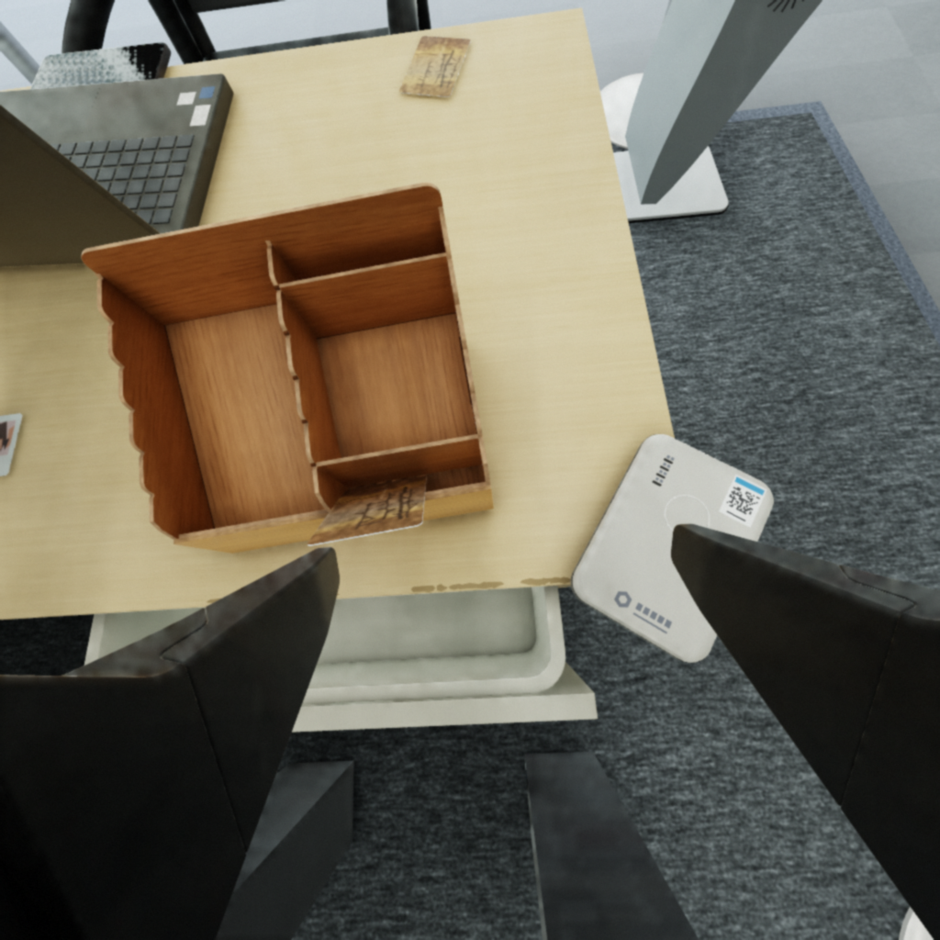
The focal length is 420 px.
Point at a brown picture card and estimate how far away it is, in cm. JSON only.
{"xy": [376, 500], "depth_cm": 23.9}
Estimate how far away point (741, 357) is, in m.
1.080
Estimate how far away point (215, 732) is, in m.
0.060
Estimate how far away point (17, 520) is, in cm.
32.1
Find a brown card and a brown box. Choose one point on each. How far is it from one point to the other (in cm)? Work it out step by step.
Brown card: at (433, 74), depth ≈ 42.4 cm
Brown box: at (365, 330), depth ≈ 26.4 cm
Offset across the image ≈ 31.4 cm
Depth offset = 42.4 − 26.4 = 16.0 cm
Straight-line distance = √(offset across the image² + depth offset²) = √(31.4² + 16.0²) = 35.2 cm
